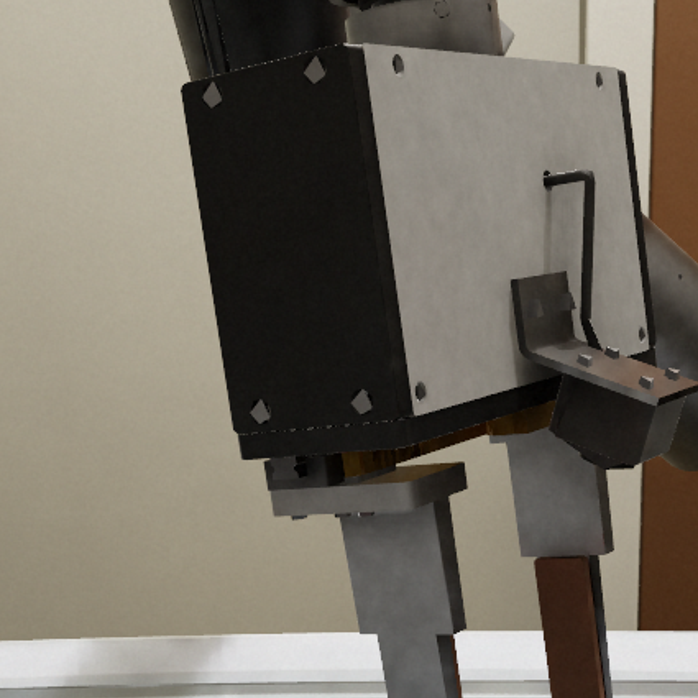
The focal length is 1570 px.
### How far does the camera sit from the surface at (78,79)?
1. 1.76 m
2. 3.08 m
1

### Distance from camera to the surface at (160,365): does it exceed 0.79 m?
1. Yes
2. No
1

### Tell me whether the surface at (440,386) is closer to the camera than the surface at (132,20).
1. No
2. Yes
2

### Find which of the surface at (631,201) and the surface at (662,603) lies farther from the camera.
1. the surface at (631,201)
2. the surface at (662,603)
2

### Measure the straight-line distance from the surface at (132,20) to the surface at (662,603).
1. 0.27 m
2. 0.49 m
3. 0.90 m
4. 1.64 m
3

